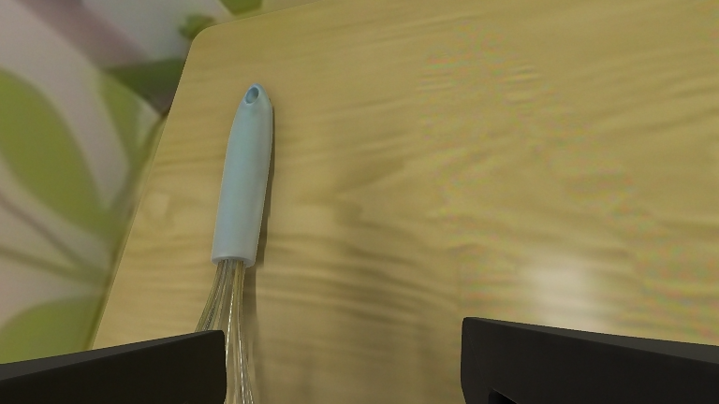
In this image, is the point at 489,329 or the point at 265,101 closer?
the point at 489,329

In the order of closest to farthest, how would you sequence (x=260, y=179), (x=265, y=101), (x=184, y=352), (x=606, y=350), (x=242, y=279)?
(x=606, y=350) → (x=184, y=352) → (x=242, y=279) → (x=260, y=179) → (x=265, y=101)

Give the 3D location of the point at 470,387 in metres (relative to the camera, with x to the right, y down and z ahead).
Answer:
(0.020, 0.034, 0.064)

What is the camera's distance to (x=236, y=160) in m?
0.198

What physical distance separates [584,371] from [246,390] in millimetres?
148

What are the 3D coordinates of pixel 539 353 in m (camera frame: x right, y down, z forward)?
(0.021, 0.018, 0.040)

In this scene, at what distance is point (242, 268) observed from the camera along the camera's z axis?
17.6 cm

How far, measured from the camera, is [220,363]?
0.222 feet

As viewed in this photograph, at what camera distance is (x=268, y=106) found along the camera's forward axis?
0.224 m

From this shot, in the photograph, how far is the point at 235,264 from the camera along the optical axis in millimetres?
183

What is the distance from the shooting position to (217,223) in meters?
0.184

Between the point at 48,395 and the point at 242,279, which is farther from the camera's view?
the point at 242,279

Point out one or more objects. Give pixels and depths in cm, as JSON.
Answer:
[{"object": "blue handled whisk", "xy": [241, 254], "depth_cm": 17.4}]

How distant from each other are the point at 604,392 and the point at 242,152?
7.74 inches

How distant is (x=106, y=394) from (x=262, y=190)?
0.534 ft

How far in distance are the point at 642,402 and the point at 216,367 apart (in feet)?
0.212

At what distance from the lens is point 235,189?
189 mm

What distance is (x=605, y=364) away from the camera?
0.030 metres
